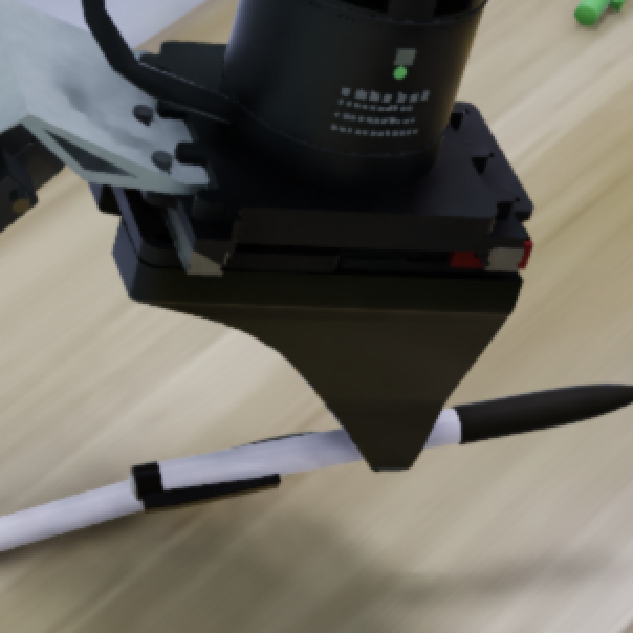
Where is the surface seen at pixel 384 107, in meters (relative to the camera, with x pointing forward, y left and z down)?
(0.629, -0.016, -0.049)

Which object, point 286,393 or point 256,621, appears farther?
point 286,393

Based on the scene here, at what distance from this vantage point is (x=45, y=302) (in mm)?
880

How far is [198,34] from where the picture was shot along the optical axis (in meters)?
1.01

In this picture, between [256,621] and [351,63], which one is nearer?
[351,63]

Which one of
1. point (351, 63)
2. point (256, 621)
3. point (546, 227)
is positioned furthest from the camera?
point (546, 227)

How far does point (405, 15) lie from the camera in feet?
2.02

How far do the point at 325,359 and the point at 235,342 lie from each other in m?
0.18

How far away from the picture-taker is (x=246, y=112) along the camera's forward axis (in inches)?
25.18

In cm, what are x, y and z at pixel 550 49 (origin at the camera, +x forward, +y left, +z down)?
(99.5, -8.6, -9.9)

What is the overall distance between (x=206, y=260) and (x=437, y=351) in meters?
0.09

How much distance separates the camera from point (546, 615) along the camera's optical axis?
2.480 ft

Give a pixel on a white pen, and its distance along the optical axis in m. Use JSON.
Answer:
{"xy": [145, 478], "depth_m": 0.714}

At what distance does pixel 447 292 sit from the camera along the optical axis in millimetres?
665

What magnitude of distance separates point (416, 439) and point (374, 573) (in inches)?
2.58

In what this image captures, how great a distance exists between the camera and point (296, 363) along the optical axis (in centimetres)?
68.0

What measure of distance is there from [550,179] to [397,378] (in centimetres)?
24.8

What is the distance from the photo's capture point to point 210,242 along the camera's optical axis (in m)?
0.62
